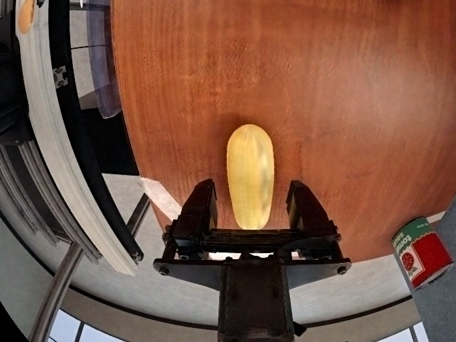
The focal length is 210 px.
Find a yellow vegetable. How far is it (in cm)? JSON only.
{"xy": [249, 215], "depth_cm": 13.7}
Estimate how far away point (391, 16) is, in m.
0.097
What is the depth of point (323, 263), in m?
0.083
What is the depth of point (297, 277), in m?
0.087
